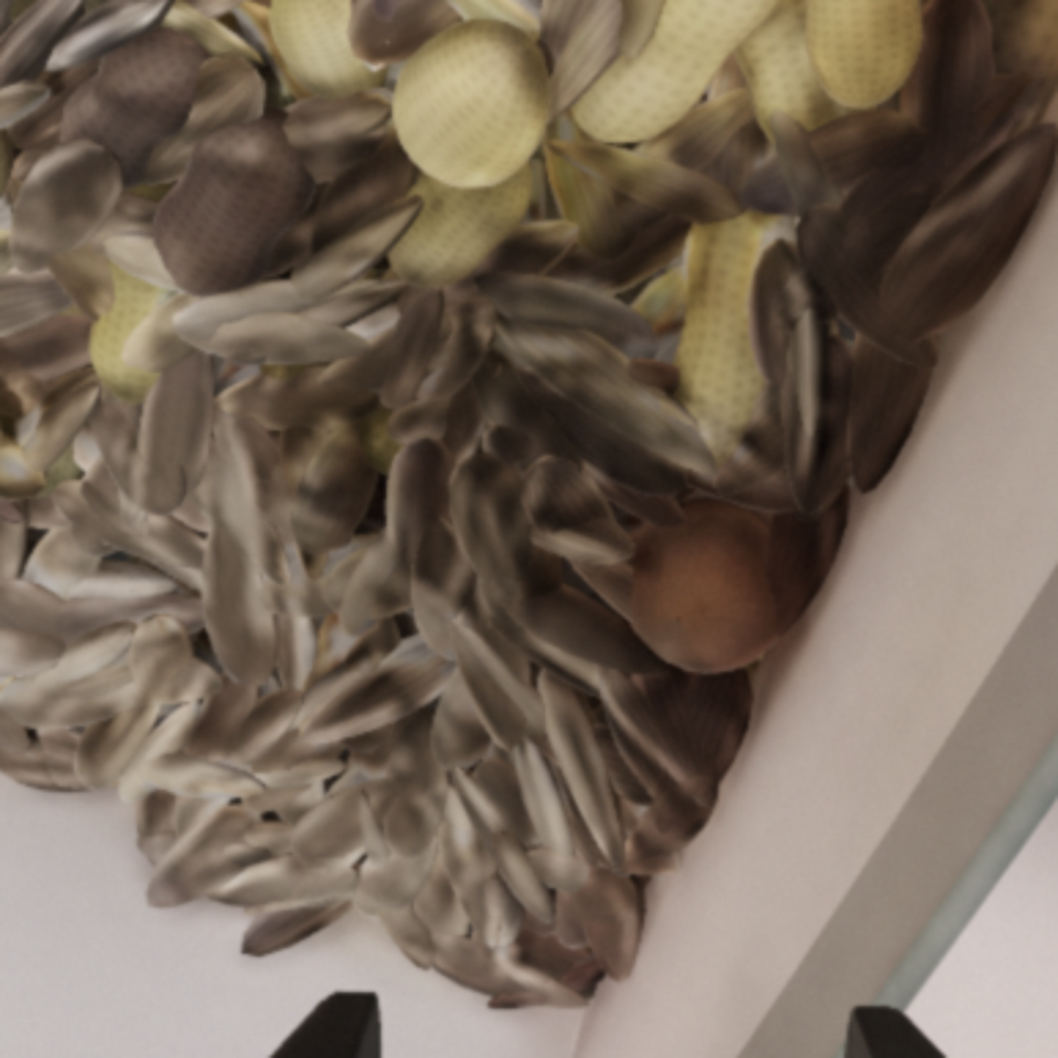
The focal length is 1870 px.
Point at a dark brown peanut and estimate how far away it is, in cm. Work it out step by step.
Location: (269, 190)
Endpoints: (186, 169), (282, 232)
Span in pixels = sqrt((282 - 186)^2 + (232 - 169)^2) = 115 px
Physical span: about 1.1 cm
Depth = focal length * physical span / span in pixels = 1870 * 1.1 / 115 = 17.9 cm
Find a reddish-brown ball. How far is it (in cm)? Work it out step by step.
Location: (730, 576)
Endpoints: (694, 498), (708, 673)
Span in pixels = sqrt((708 - 694)^2 + (673 - 498)^2) = 176 px
Physical span: about 2.0 cm
Depth = focal length * physical span / span in pixels = 1870 * 2.0 / 176 = 21.2 cm
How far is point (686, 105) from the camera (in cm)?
18.1
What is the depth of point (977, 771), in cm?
12.8
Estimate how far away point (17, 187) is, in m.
0.197
